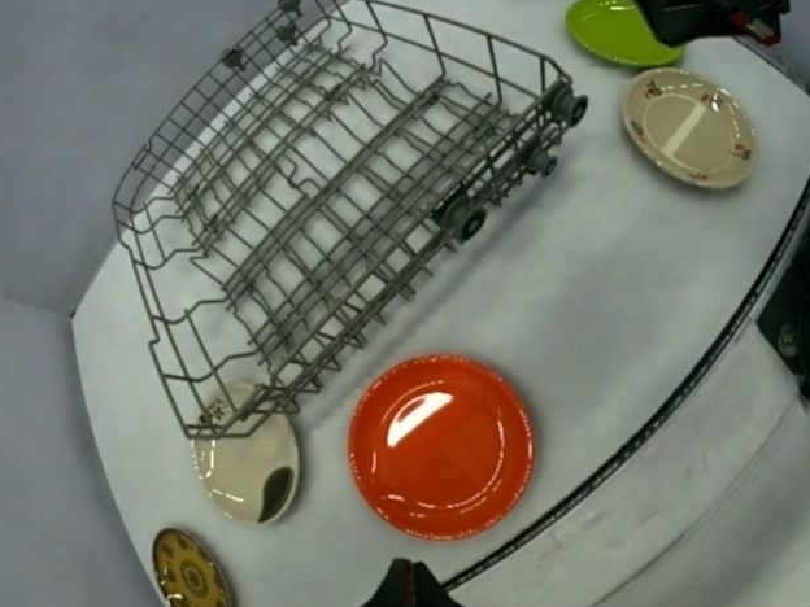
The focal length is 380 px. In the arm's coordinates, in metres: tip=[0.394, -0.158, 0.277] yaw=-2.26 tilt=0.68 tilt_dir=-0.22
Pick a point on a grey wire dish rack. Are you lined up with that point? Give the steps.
Grey wire dish rack: at (462, 219)
Spot straight below the gripper: (488, 460)
Error right in the picture ≈ 0.003 m
Error up in the picture ≈ 0.161 m
Picture right, in the arm's axes = (cos(yaw), sin(yaw)) = (cos(-2.26), sin(-2.26)) = (-0.636, -0.772)
Picture up, in the arm's axes = (-sin(yaw), cos(yaw)) = (0.772, -0.636)
Move = error right × picture right + error up × picture up = 0.003 × (-0.636, -0.772) + 0.161 × (0.772, -0.636) = (0.122, -0.105) m
Goal = tip + move = (0.394, -0.158) + (0.122, -0.105) = (0.516, -0.263) m
Length of the move = √(0.122² + (-0.105)²) = 0.161 m
Lined up (within 0.02 m)? 0.161 ≥ 0.02, so no
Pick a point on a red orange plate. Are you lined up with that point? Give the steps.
Red orange plate: at (434, 458)
Spot straight below the gripper: (488, 460)
Error right in the picture ≈ -0.044 m
Error up in the picture ≈ 0.001 m
Picture right, in the arm's axes = (cos(yaw), sin(yaw)) = (cos(-2.26), sin(-2.26)) = (-0.636, -0.772)
Picture up, in the arm's axes = (-sin(yaw), cos(yaw)) = (0.772, -0.636)
Move = error right × picture right + error up × picture up = -0.044 × (-0.636, -0.772) + 0.001 × (0.772, -0.636) = (0.029, 0.033) m
Goal = tip + move = (0.394, -0.158) + (0.029, 0.033) = (0.423, -0.125) m
Length of the move = √(0.029² + 0.033²) = 0.044 m
Lined up (within 0.02 m)? 0.044 ≥ 0.02, so no
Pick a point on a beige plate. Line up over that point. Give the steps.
Beige plate: at (682, 138)
Spot straight below the gripper: (488, 460)
Error right in the picture ≈ 0.221 m
Error up in the picture ≈ 0.270 m
Picture right, in the arm's axes = (cos(yaw), sin(yaw)) = (cos(-2.26), sin(-2.26)) = (-0.636, -0.772)
Picture up, in the arm's axes = (-sin(yaw), cos(yaw)) = (0.772, -0.636)
Move = error right × picture right + error up × picture up = 0.221 × (-0.636, -0.772) + 0.270 × (0.772, -0.636) = (0.068, -0.342) m
Goal = tip + move = (0.394, -0.158) + (0.068, -0.342) = (0.462, -0.500) m
Length of the move = √(0.068² + (-0.342)²) = 0.349 m
Lined up already (within 0.02 m)? 0.349 ≥ 0.02, so no
